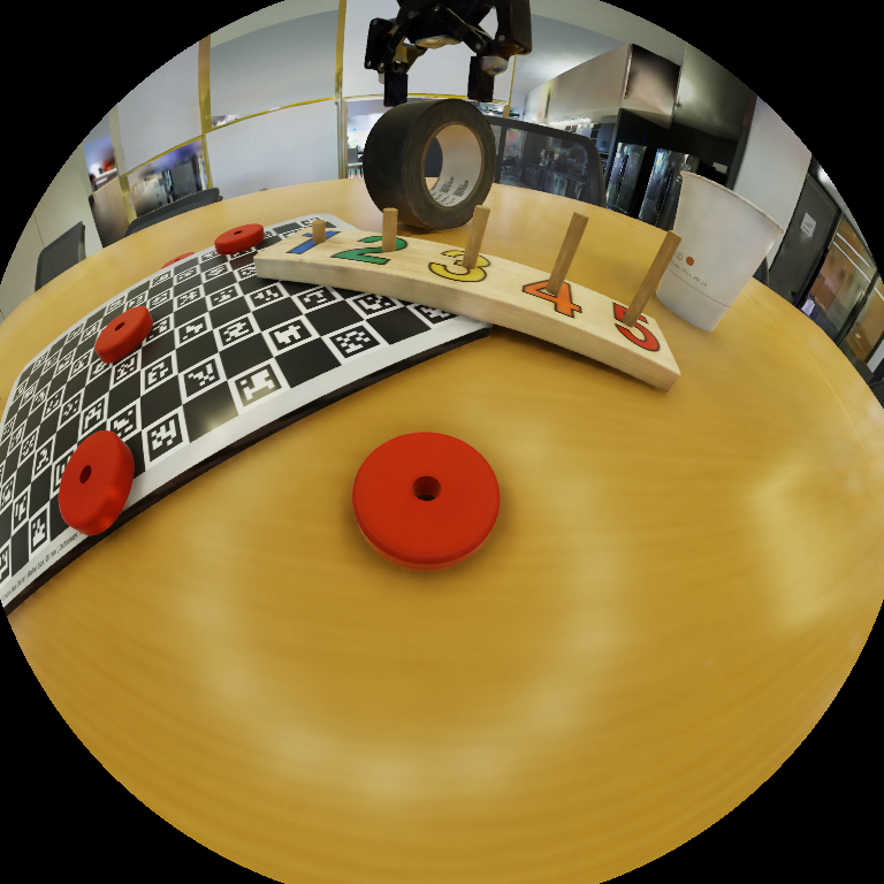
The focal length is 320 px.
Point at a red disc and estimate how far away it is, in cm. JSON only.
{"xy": [411, 465], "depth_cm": 8.1}
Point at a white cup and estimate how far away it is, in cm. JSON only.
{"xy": [729, 257], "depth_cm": 13.0}
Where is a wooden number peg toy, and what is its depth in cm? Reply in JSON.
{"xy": [373, 253], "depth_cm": 13.4}
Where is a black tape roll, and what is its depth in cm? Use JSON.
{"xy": [397, 178], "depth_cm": 17.7}
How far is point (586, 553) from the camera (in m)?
0.08
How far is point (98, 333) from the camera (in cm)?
10.9
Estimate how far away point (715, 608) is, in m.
0.07
